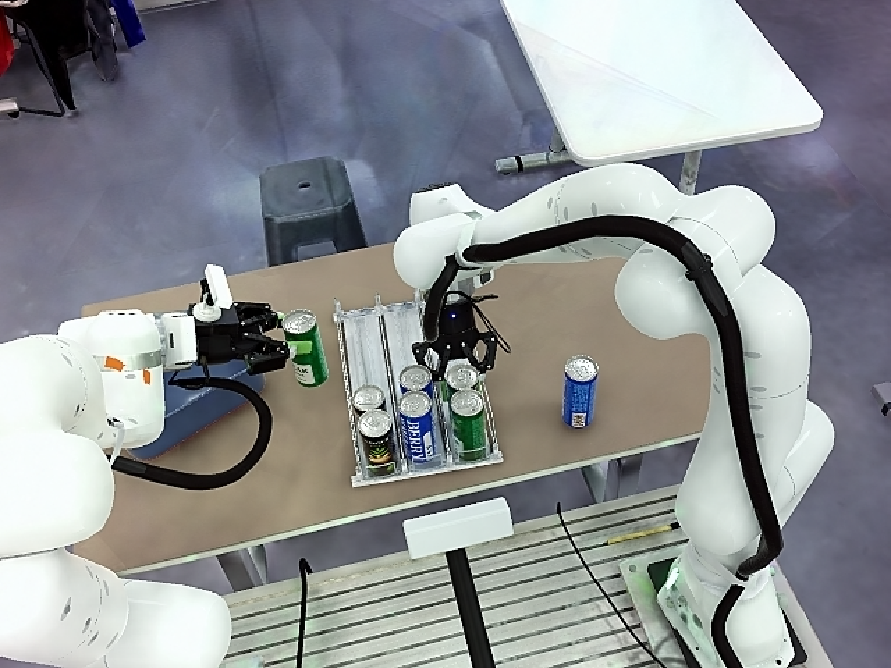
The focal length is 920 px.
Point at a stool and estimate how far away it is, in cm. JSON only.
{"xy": [330, 221], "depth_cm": 265.7}
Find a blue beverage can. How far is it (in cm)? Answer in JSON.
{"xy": [419, 411], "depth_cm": 140.4}
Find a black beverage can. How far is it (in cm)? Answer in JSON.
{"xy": [376, 446], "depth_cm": 141.2}
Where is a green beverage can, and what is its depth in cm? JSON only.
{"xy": [294, 330], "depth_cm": 139.2}
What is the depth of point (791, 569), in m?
2.301
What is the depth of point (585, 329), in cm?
167.9
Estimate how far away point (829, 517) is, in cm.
239.1
